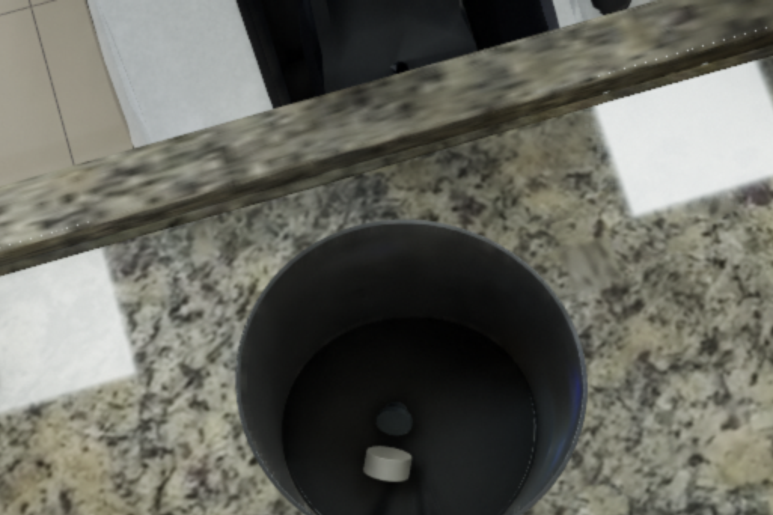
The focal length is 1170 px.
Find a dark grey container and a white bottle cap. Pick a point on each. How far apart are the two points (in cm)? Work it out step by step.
Dark grey container: at (437, 348), depth ≈ 62.0 cm
White bottle cap: at (391, 469), depth ≈ 58.4 cm
Offset across the image ≈ 6.5 cm
Depth offset = 62.0 - 58.4 = 3.6 cm
Straight-line distance = sqrt(offset across the image^2 + depth offset^2) = sqrt(6.5^2 + 3.6^2) = 7.4 cm
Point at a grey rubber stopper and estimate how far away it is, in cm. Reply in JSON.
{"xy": [392, 413], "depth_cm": 59.7}
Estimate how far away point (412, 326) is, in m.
0.622
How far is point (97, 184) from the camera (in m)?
0.615
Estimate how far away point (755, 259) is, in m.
0.633
